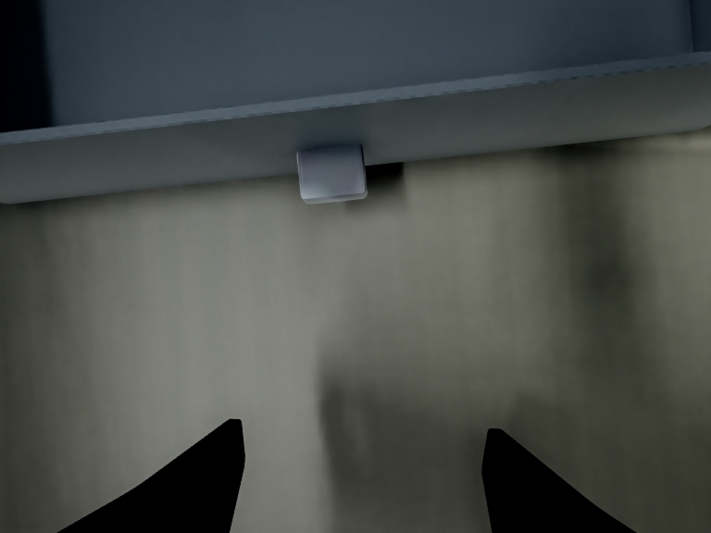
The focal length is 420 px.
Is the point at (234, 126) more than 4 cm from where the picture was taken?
Yes
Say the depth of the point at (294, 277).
14.4 cm
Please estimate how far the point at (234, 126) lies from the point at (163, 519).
7.4 cm
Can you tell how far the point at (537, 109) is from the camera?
9.9 cm
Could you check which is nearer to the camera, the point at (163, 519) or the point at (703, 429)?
The point at (163, 519)
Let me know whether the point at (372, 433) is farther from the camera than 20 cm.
No
